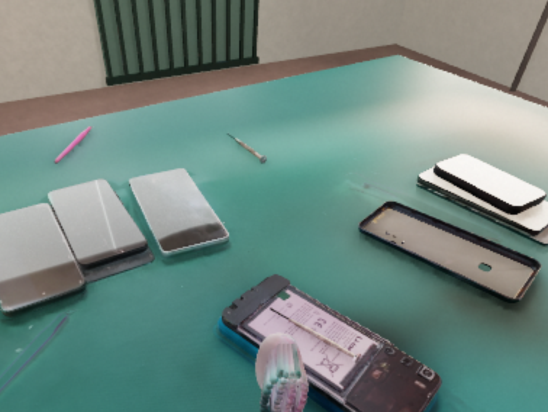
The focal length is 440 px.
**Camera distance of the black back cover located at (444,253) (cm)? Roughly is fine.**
I'd estimate 48cm.

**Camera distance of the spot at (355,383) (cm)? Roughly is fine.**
I'd estimate 31cm.

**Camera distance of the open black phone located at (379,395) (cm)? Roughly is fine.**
I'd estimate 31cm.

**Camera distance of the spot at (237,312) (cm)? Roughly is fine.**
I'd estimate 36cm.

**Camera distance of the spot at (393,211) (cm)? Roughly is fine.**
I'd estimate 55cm.

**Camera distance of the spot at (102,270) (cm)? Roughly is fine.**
I'd estimate 42cm.

